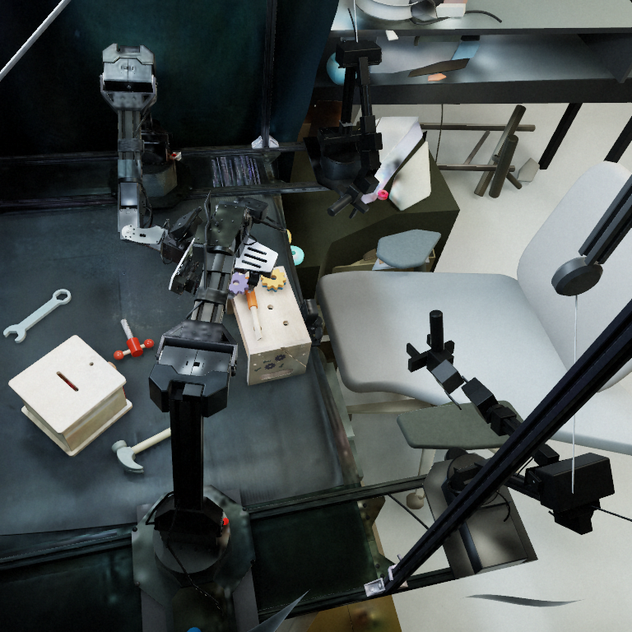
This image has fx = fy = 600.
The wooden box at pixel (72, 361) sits 1130 mm from the camera.
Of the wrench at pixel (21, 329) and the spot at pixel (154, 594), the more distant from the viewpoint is the wrench at pixel (21, 329).
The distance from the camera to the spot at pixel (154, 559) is 1019 mm.
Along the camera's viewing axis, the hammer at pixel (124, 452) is 1126 mm out.
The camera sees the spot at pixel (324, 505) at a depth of 1124 mm.
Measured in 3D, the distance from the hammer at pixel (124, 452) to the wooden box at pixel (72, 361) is 197 mm.
